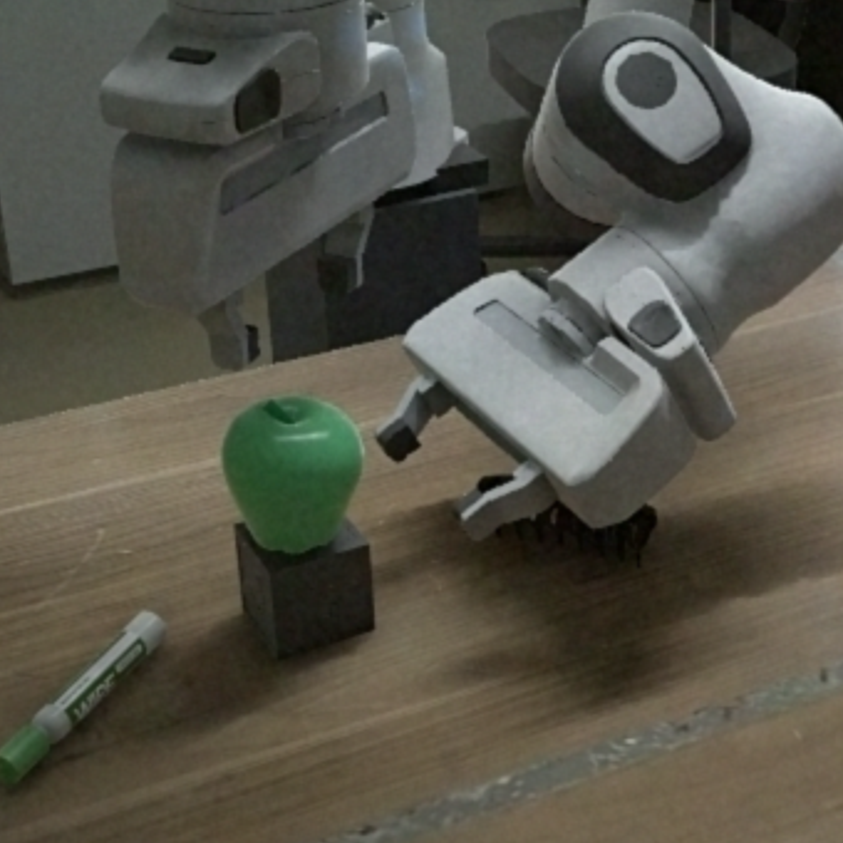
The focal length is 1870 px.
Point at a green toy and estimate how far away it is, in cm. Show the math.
Position in the image: (321, 452)
Edge pixels: (292, 396), (292, 552)
Apparent span = 552 − 396 = 156 px
Actual span ≈ 7.8 cm
Depth = focal length × actual span / apparent span = 1870 × 7.8 / 156 = 93.5 cm
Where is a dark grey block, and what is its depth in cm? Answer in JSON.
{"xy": [333, 608], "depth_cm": 96.0}
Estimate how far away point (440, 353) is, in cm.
102.0
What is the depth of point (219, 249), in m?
0.807
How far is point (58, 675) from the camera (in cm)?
94.7
